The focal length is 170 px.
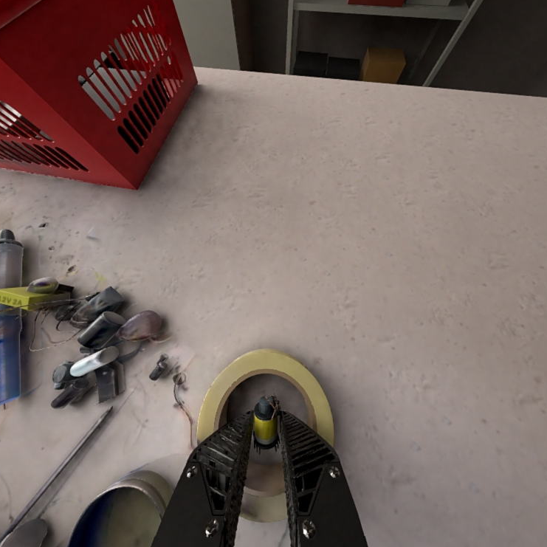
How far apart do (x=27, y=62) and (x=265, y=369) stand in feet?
0.907

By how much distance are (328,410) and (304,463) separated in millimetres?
47

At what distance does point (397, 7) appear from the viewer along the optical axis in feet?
3.127

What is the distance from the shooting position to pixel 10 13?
0.337 ft

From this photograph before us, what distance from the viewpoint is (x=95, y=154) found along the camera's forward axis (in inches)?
6.74

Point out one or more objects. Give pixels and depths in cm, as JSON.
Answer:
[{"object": "capacitor", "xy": [95, 332], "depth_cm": 14.8}, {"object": "purplish-brown egg-shaped component", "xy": [145, 324], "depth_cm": 15.7}, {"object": "yellow transformer", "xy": [43, 294], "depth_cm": 15.6}, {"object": "dark grey electronic component", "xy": [105, 375], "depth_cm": 15.1}, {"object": "red plastic basket", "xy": [54, 26], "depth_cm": 12.3}]

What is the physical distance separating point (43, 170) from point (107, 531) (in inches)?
14.62

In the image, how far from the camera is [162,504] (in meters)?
0.119

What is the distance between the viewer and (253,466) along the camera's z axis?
13.3 centimetres

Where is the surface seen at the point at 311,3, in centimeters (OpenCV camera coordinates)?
(21.9, -159.1, 98.0)

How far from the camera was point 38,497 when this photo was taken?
127mm

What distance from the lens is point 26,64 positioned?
0.115 metres

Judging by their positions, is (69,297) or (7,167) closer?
(69,297)

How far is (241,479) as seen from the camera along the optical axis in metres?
0.093

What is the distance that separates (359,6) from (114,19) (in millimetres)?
1661

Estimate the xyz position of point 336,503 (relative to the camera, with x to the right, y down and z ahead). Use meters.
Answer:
(0.025, 0.093, 0.072)

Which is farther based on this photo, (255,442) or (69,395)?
(69,395)

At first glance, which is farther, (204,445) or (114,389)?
(114,389)
